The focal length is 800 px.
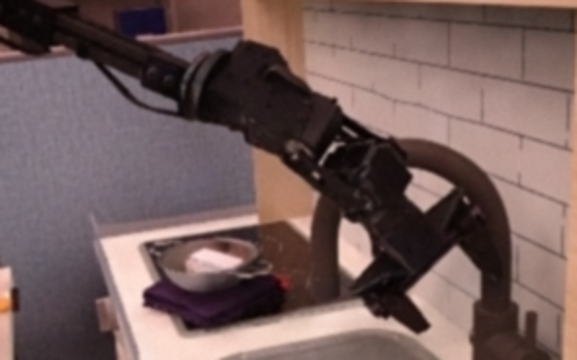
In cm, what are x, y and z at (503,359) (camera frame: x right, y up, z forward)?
(14.9, -12.5, 56.6)

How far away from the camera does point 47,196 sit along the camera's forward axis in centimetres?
104.3

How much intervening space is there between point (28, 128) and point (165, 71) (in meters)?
0.568

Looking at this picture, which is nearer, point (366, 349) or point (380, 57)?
point (366, 349)

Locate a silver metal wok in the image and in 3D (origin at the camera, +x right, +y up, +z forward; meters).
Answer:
(171, 263), at (-0.117, -0.083, 0.787)

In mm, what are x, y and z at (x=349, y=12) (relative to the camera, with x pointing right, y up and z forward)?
(61, 171, 839)

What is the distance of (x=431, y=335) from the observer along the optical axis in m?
0.696

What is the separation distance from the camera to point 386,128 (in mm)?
793

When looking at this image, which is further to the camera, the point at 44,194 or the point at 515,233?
the point at 44,194

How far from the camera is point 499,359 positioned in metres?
0.570

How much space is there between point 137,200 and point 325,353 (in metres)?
0.482

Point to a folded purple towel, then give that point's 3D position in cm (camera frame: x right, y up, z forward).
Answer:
(196,310), at (-8.4, -11.9, 72.0)

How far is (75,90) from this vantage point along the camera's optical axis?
102.4 cm

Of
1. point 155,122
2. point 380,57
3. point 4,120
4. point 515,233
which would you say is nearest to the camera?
point 515,233

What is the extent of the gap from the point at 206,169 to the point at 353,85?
321 mm

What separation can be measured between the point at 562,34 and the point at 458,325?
0.285m

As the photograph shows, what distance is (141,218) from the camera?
109.2 centimetres

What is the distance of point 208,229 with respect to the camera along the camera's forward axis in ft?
3.306

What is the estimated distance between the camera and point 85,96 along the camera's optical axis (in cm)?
103.0
